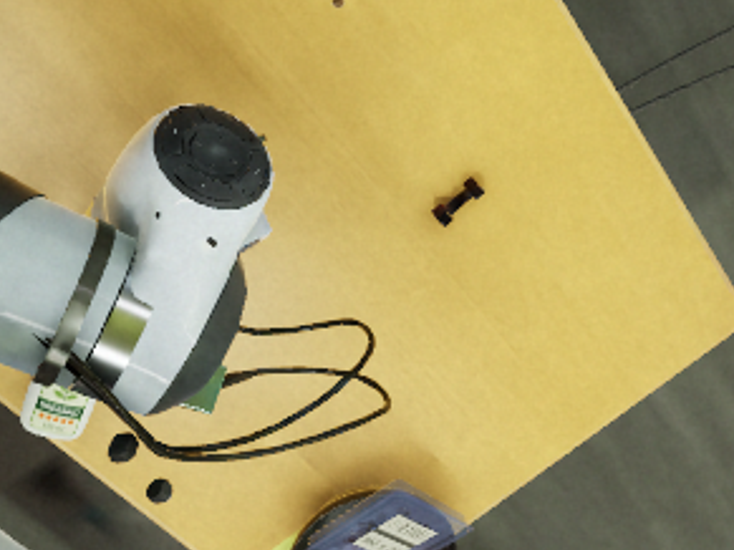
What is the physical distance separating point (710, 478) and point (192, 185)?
1.819 m

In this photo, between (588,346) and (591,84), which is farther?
(588,346)

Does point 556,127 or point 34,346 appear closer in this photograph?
point 34,346

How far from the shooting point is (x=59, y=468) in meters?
1.870

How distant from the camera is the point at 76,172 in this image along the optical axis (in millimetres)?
896

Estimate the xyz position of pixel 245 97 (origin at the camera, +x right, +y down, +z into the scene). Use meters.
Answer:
(-0.096, -0.144, 0.891)

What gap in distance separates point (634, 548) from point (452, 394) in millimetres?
1338

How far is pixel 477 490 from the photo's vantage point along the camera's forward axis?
1.108 metres

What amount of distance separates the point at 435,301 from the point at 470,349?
6.7 centimetres

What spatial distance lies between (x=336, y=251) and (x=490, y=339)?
183mm

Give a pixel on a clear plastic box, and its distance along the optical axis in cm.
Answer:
(359, 538), 101.2 cm

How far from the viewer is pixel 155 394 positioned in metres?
0.618

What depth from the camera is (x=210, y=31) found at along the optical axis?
0.865 m

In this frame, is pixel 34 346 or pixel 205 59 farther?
pixel 205 59

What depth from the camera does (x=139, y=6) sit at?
0.849m

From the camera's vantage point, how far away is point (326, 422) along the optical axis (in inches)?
40.86

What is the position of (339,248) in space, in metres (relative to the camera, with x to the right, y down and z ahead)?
(-0.023, -0.023, 0.961)

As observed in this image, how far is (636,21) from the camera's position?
1694 millimetres
